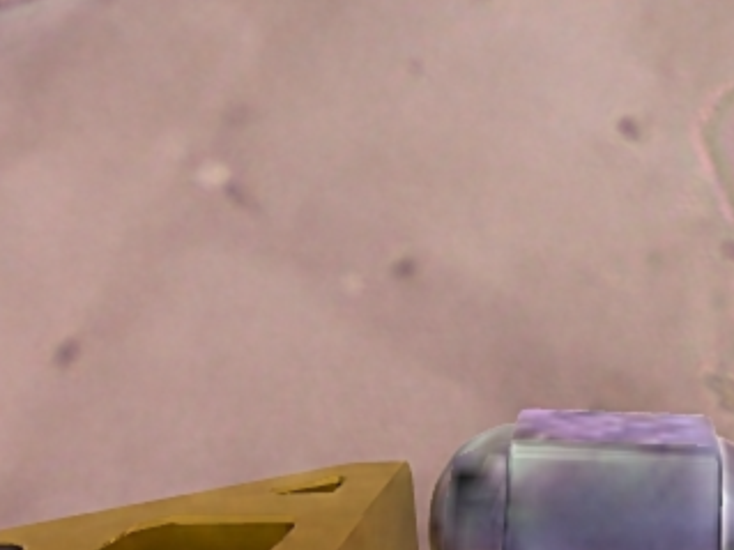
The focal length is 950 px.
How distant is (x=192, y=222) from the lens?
184 millimetres

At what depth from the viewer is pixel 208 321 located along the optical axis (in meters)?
0.18

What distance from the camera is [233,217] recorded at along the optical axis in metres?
0.18

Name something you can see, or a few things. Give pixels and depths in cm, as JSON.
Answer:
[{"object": "chrome wheel nut", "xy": [551, 541], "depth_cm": 7.6}]

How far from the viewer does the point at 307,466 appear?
0.562ft

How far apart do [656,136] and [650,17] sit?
22 millimetres

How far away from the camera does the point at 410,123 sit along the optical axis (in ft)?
0.58

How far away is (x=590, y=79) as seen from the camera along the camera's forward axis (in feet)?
0.56

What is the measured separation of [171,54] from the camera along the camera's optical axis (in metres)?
0.19

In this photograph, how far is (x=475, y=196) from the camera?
172 millimetres

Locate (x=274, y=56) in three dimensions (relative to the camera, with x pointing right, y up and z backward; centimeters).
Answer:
(-1.6, 4.0, -18.6)

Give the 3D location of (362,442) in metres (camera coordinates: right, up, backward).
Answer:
(0.000, -0.030, -0.169)
